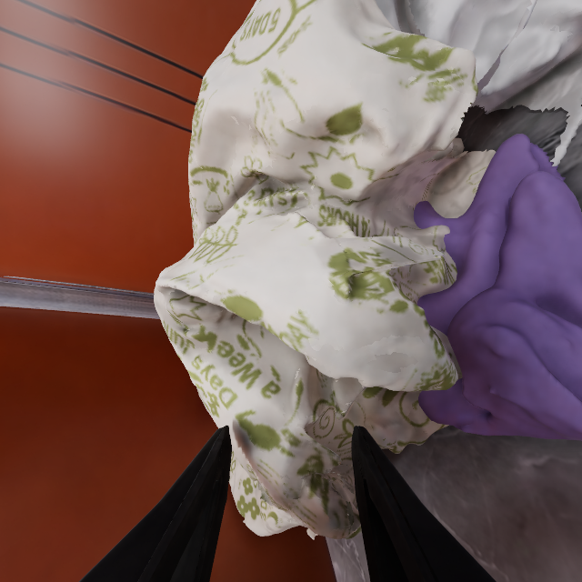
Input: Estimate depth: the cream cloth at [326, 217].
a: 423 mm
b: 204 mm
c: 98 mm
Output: c
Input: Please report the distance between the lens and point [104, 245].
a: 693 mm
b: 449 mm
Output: b
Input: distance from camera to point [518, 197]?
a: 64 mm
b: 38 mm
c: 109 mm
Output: c
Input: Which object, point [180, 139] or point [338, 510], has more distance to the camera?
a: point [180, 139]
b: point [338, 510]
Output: a
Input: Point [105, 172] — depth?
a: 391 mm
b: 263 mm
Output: a
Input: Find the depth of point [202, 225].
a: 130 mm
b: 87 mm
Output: a
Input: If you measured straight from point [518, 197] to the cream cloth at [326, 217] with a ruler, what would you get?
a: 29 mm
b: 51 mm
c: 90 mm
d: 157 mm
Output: c
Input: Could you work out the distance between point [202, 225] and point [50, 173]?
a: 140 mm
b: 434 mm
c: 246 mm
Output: b
